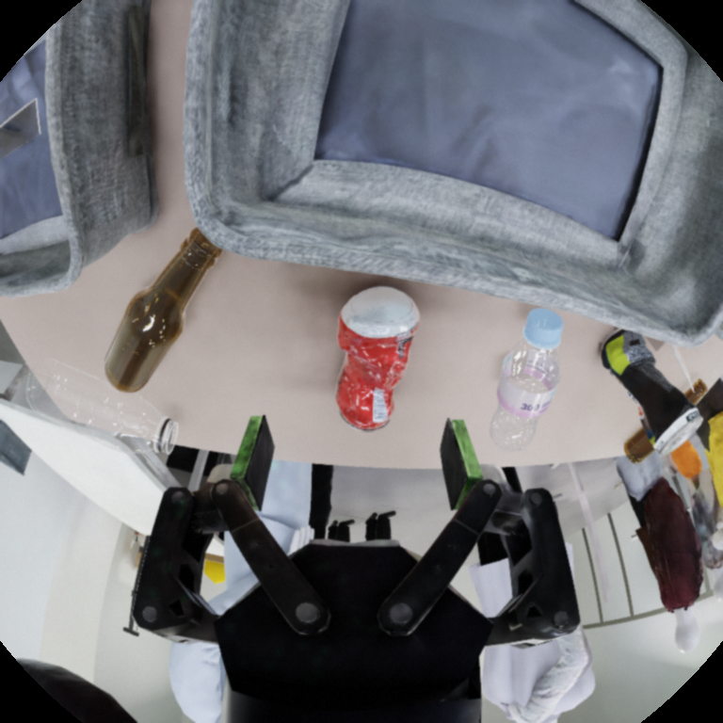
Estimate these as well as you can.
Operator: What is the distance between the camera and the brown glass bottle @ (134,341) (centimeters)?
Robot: 19.7 centimeters.
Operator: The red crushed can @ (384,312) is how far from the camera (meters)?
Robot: 0.198 meters.
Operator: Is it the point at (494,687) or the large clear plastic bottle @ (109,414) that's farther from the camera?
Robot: The point at (494,687).
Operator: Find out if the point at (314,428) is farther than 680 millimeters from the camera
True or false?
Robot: False.
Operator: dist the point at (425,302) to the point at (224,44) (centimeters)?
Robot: 21.7 centimeters.
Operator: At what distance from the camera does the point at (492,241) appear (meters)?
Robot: 0.181 meters.
